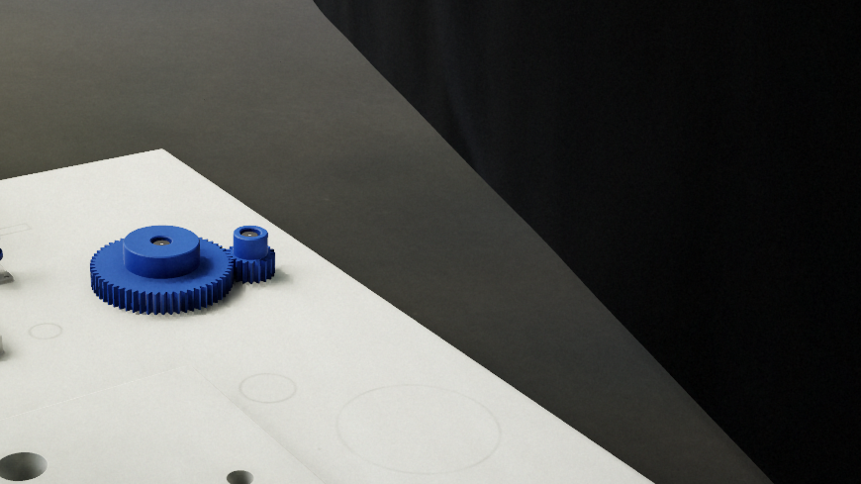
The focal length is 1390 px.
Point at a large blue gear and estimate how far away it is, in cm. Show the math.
Pixel: (161, 269)
Opposite edges: (90, 269), (233, 269)
Size in the image = 233 − 90 = 143 px
Physical size ≈ 6.2 cm
Depth = focal length × physical size / size in the image = 1390 × 6.2 / 143 = 60.3 cm
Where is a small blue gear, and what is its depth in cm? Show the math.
Pixel: (253, 250)
Opposite edges: (250, 225), (250, 283)
Size in the image = 283 − 225 = 58 px
Physical size ≈ 2.7 cm
Depth = focal length × physical size / size in the image = 1390 × 2.7 / 58 = 64.7 cm
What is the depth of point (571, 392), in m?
0.562
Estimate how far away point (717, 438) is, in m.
0.537
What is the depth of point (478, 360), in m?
0.581
